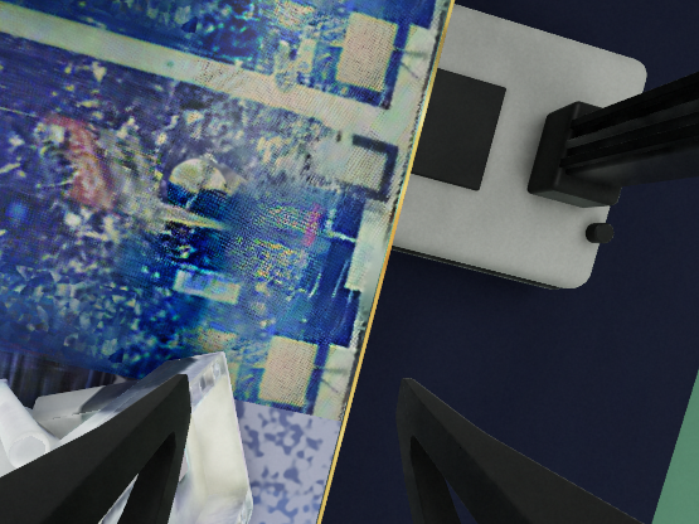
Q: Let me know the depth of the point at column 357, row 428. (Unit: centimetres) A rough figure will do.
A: I'd say 105 centimetres.
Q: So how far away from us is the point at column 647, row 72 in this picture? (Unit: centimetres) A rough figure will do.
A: Its depth is about 111 centimetres.
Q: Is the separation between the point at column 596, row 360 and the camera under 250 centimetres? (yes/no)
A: Yes
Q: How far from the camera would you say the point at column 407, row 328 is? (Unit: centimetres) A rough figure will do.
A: The depth is 105 centimetres.
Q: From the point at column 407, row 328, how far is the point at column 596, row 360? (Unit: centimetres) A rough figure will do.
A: Somewhere around 49 centimetres.
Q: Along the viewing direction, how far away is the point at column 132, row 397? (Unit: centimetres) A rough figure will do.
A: Estimated at 19 centimetres.
